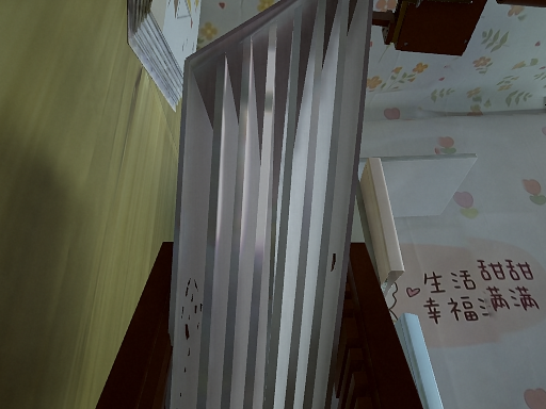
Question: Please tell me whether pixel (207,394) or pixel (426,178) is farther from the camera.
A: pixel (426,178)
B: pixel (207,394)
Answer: A

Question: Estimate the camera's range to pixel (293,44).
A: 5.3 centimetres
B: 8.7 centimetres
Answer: B

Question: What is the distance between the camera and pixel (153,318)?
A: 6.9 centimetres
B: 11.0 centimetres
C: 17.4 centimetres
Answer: A

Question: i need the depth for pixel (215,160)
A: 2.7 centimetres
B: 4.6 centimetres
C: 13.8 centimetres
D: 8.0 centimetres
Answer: D

